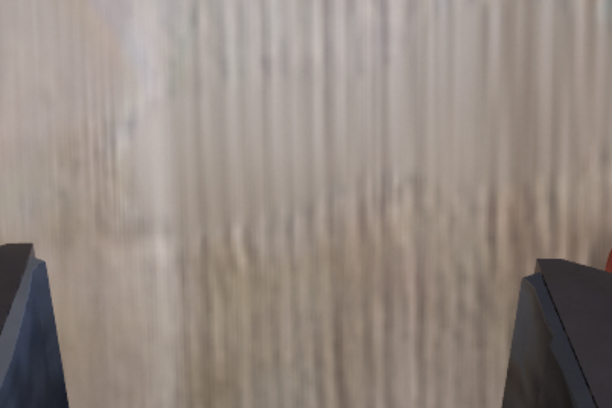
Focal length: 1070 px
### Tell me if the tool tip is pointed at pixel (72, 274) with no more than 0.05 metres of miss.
nope

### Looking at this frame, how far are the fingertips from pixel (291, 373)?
Distance from the fingertips to pixel (291, 373): 0.091 metres.

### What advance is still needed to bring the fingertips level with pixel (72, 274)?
Counting only the direction the gripper points, pixel (72, 274) is ahead of the jaw tips by 0.072 metres.

